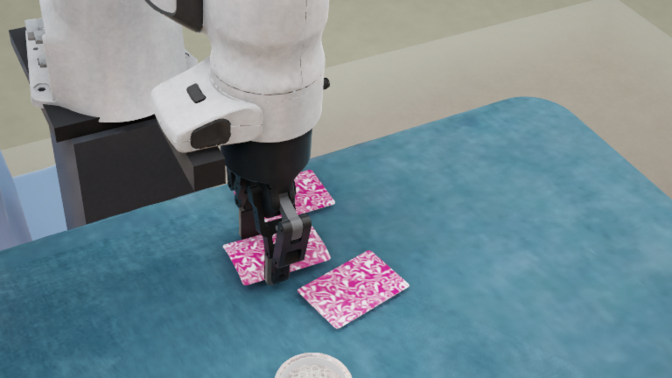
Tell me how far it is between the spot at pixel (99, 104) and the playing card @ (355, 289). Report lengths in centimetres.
Roughly 34.7 centimeters

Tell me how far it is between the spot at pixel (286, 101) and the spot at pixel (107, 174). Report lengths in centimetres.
Roughly 39.6 centimeters

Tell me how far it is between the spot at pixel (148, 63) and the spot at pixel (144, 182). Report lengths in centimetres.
Roughly 14.9 centimeters

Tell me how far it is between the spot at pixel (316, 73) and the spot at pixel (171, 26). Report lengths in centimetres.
Roughly 34.8 centimeters

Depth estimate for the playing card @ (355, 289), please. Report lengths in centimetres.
Roughly 84.7 centimeters

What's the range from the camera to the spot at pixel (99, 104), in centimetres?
Roughly 98.2 centimeters

